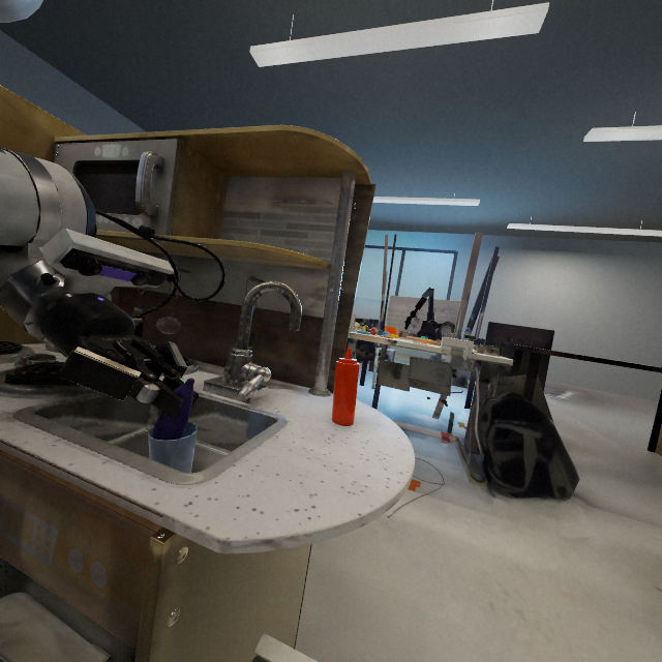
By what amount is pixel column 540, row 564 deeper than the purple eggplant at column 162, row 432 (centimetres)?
about 64.0 cm
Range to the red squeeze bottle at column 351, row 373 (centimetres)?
about 39.8 cm
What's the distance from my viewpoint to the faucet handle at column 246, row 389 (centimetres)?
about 40.3 cm
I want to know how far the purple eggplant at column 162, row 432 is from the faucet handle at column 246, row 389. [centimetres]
about 12.2 cm
